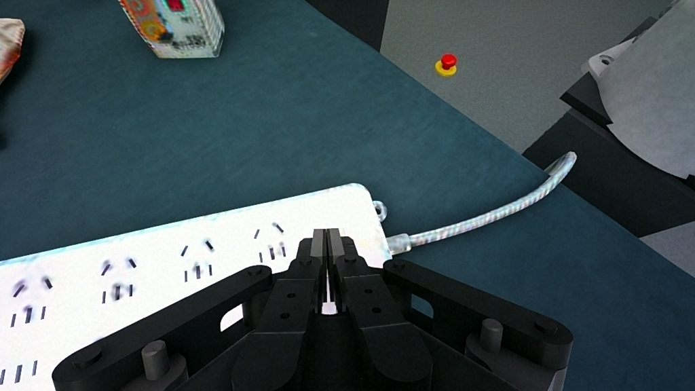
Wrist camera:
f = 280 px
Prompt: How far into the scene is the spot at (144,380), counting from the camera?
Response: That's 0.069 m.

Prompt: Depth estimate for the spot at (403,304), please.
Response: Roughly 0.106 m.

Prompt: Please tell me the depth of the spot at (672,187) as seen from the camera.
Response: Its depth is about 0.249 m.

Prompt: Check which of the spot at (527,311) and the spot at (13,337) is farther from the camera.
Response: My answer is the spot at (13,337).

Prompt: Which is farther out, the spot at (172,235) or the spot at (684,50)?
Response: The more distant is the spot at (684,50).

